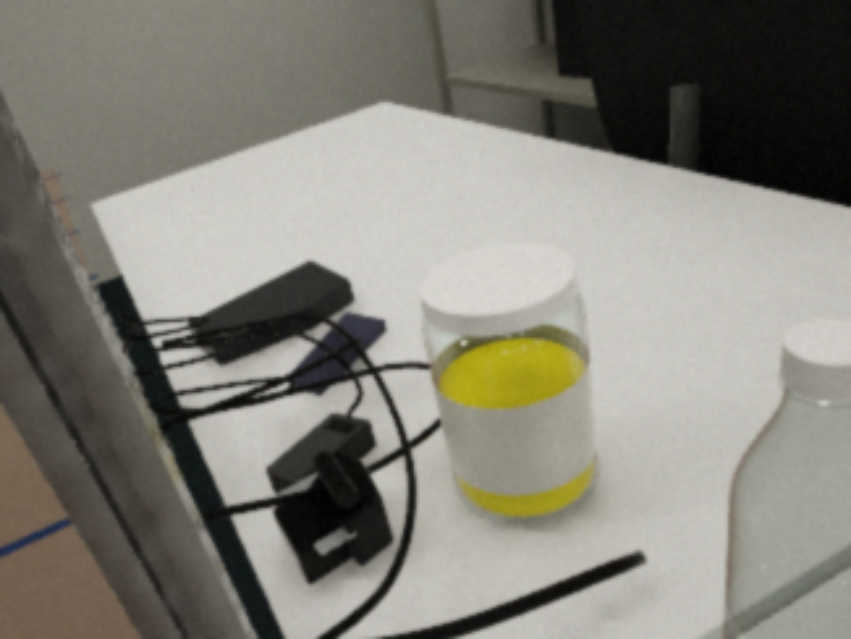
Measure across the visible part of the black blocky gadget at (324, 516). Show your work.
Actual size ≈ 7.6 cm
Edges: (282, 538), (379, 490)
Size in pixels = √((379 - 282)² + (538 - 490)²) = 108 px
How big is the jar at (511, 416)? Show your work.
Actual size ≈ 19.0 cm
Edges: (497, 244), (521, 525)
Size in pixels = √((521 - 497)² + (525 - 244)²) = 282 px
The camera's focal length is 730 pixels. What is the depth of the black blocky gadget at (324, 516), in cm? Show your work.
Distance from the camera = focal length × actual size / size in pixels = 730 × 7.6 / 108 = 51.4 cm
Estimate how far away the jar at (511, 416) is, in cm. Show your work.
Distance from the camera = focal length × actual size / size in pixels = 730 × 19.0 / 282 = 49.2 cm
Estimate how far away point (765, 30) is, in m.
0.847
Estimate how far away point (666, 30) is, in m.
0.976
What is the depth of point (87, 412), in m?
0.202
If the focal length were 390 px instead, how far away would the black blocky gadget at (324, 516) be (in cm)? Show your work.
Distance from the camera = focal length × actual size / size in pixels = 390 × 7.6 / 108 = 27.4 cm
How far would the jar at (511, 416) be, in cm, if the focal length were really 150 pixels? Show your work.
Distance from the camera = focal length × actual size / size in pixels = 150 × 19.0 / 282 = 10.1 cm
